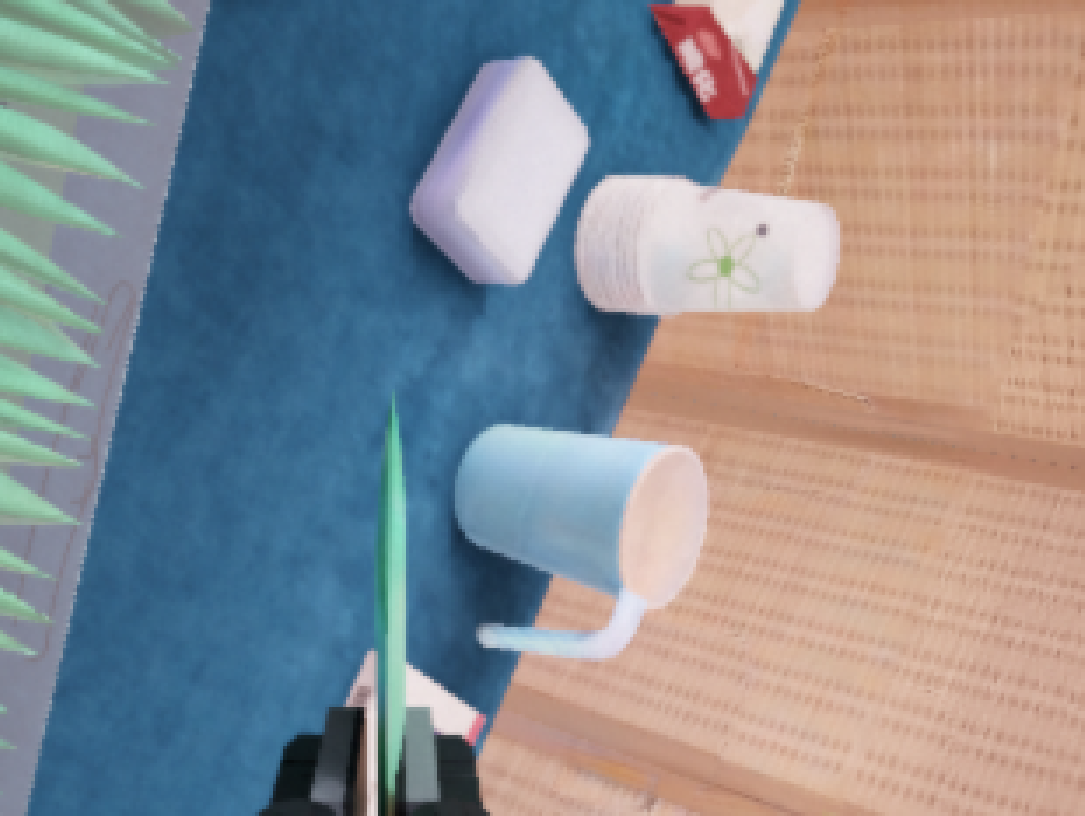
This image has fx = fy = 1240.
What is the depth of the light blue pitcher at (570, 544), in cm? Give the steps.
True size ≈ 11.5 cm
Opposite edges: (462, 531), (695, 560)
Apparent size = √((695 − 462)² + (560 − 531)²) = 235 px
Distance from the camera = focal length × true size / apparent size = 1240 × 11.5 / 235 = 60.7 cm
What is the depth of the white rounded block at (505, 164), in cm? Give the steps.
True size ≈ 9.2 cm
Opposite edges: (457, 262), (550, 77)
Apparent size = √((550 − 457)² + (262 − 77)²) = 207 px
Distance from the camera = focal length × true size / apparent size = 1240 × 9.2 / 207 = 55.1 cm
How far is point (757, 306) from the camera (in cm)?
62.6
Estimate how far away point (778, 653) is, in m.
1.237
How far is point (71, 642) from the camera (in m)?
0.457
